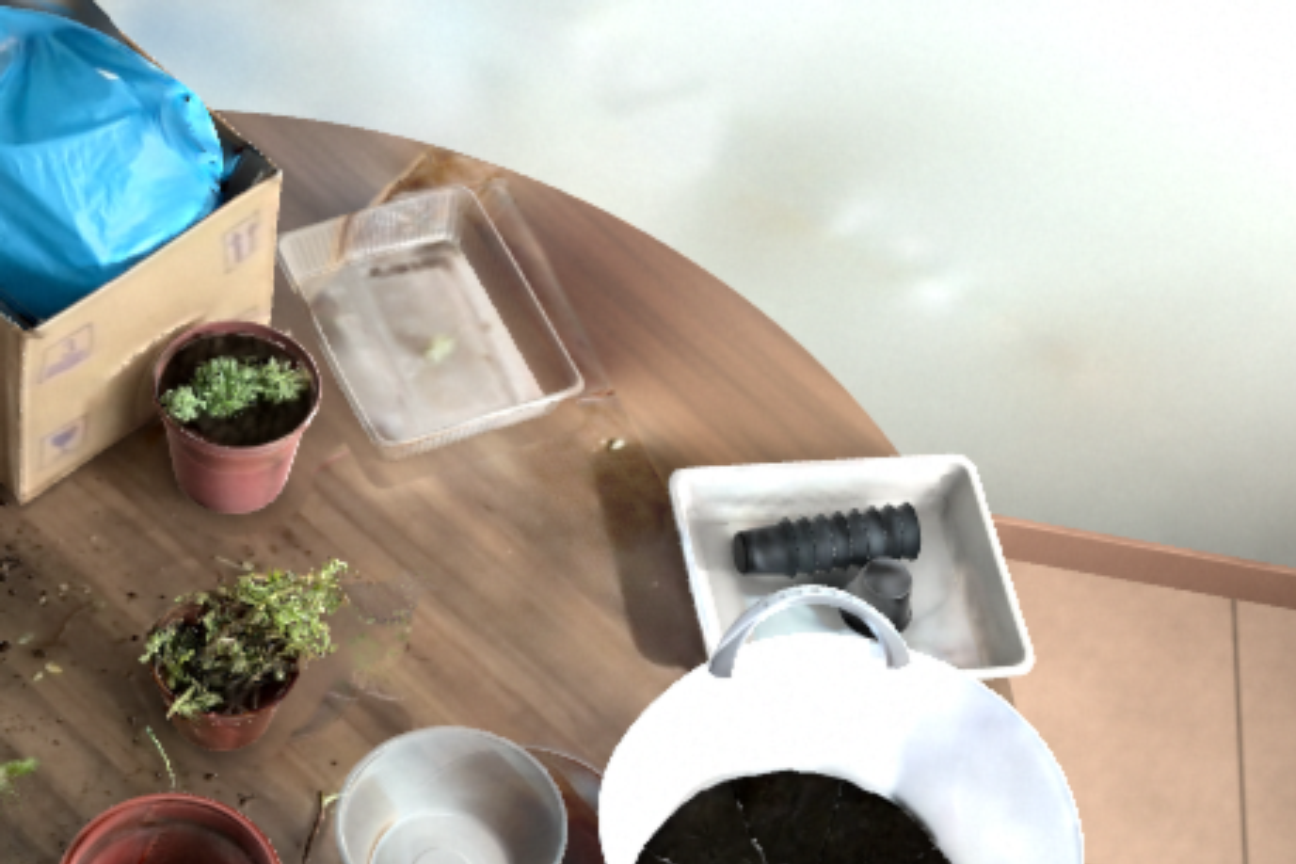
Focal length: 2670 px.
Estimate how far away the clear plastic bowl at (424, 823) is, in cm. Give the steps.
True size ≈ 16.6 cm
Edge pixels: (333, 820), (567, 820)
Apparent size = 567 − 333 = 234 px
Depth = focal length × true size / apparent size = 2670 × 16.6 / 234 = 189.4 cm
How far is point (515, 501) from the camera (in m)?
2.16
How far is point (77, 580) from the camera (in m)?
2.04
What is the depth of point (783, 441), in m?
2.25
